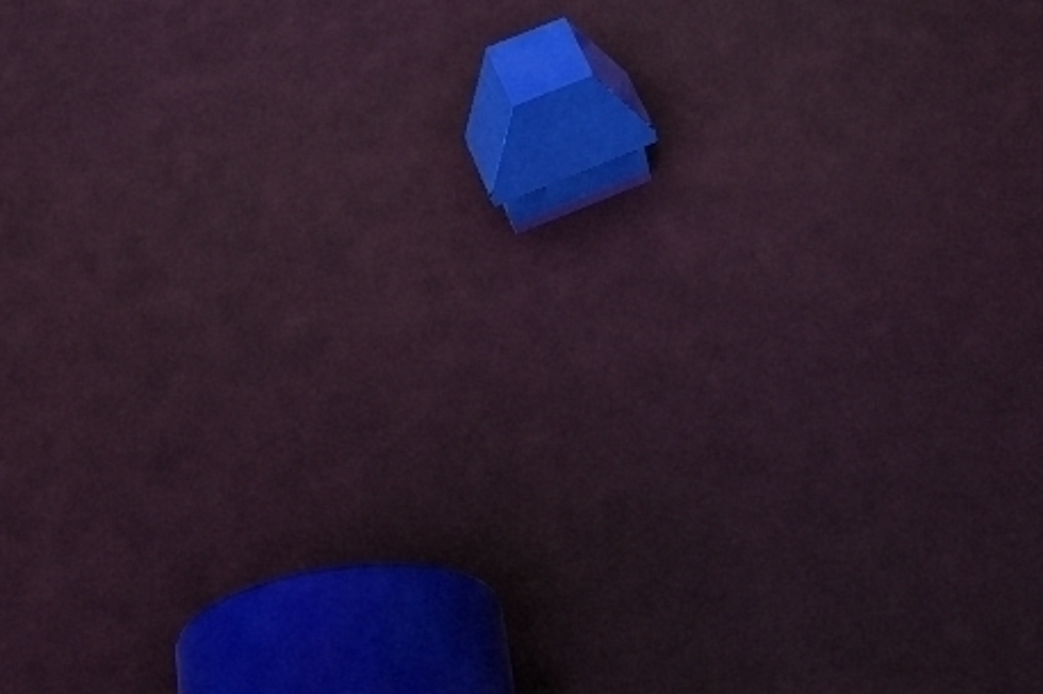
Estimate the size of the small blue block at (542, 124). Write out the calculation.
Physical size: about 2.1 cm
Opposite edges: (471, 153), (632, 88)
Size in pixels = sqrt((632 - 471)^2 + (153 - 88)^2) = 174 px
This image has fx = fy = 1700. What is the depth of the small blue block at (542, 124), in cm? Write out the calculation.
Depth = focal length * physical size / size in pixels = 1700 * 2.1 / 174 = 20.5 cm
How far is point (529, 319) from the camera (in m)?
0.21
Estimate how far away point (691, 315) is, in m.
0.21
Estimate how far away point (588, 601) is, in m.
0.19
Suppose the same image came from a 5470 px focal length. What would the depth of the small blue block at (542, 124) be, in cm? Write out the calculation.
Depth = focal length * physical size / size in pixels = 5470 * 2.1 / 174 = 66.0 cm
